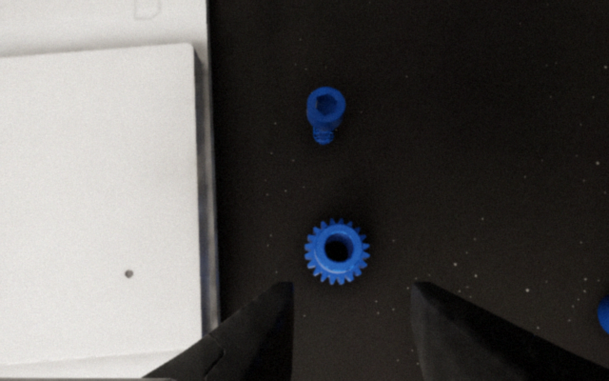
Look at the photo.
Depth aside, aligning with the blue small cylindrical fastener at (x=325, y=117) needs a move of 1cm left and 4cm up.
Depth aside, aligning with the point at (x=233, y=213) needs a move of 4cm left and 0cm up.
Depth aside, aligning with the point at (x=254, y=93) needs a move of 3cm left and 5cm up.
Horizontally, the point at (x=420, y=253) is offset from the gripper to the right.
For the fingertips to be even with the blue small cylindrical fastener at (x=325, y=117), the arm must advance 5cm.
Measured along the approach axis, the fingertips are short of the point at (x=254, y=93) by 8cm.
The fingertips would draw even with the point at (x=233, y=213) after a forward move of 6cm.
